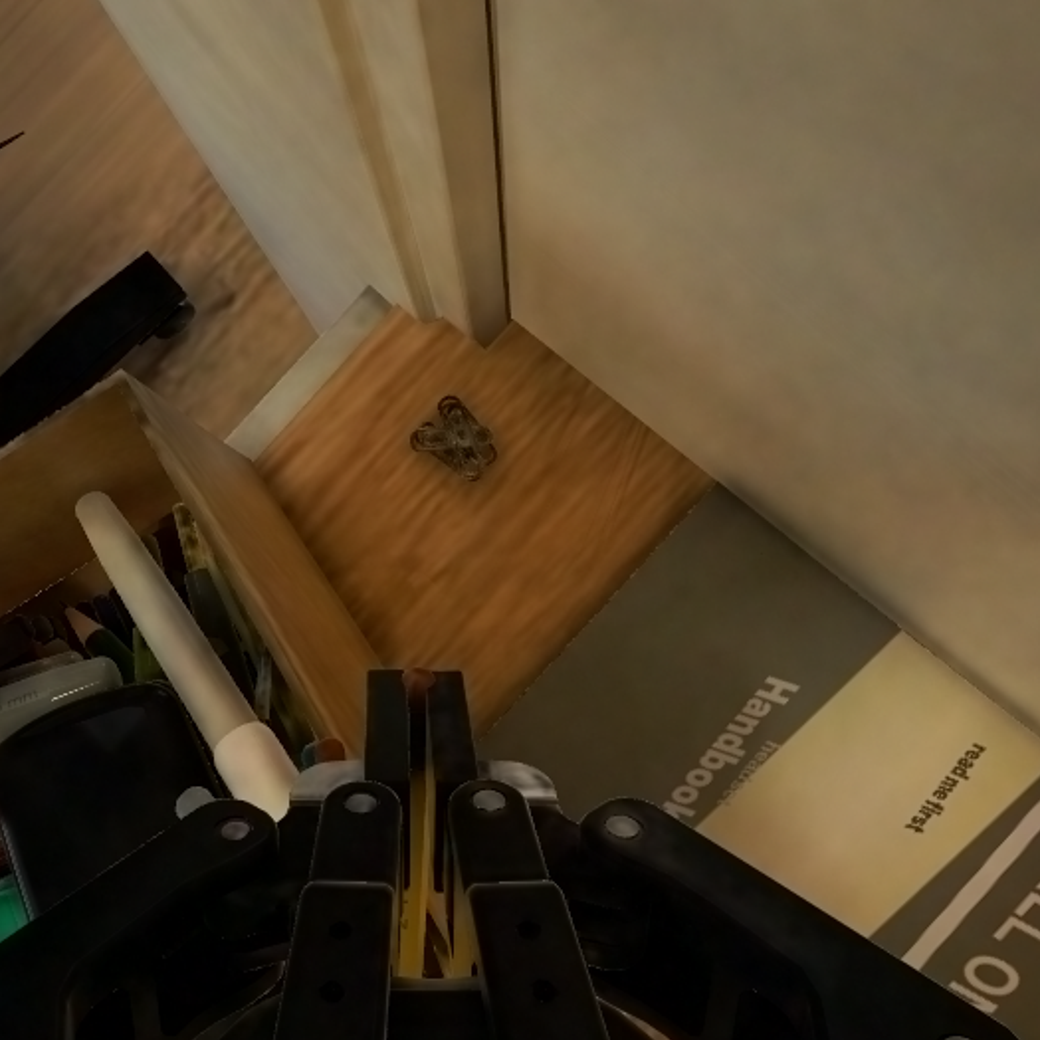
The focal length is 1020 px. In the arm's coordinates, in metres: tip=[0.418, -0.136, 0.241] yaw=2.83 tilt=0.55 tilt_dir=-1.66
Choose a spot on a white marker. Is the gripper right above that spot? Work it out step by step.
White marker: at (179, 632)
Where the gripper would land: (462, 697)
Gap right in the image ≈ -0.069 m
Gap up in the image ≈ 0.019 m
Image right, in the arm's axes = (cos(yaw), sin(yaw)) = (cos(2.83), sin(2.83)) = (-0.952, 0.307)
Image up, in the arm's axes = (-sin(yaw), cos(yaw)) = (-0.307, -0.952)
Move = gap right × image right + gap up × image up = -0.069 × (-0.952, 0.307) + 0.019 × (-0.307, -0.952) = (0.060, -0.039) m
Target = tip + move = (0.418, -0.136) + (0.060, -0.039) = (0.478, -0.175) m
Distance to move = √(0.060² + (-0.039)²) = 0.072 m
Lined up (within 0.02 m)? 0.072 ≥ 0.02, so no
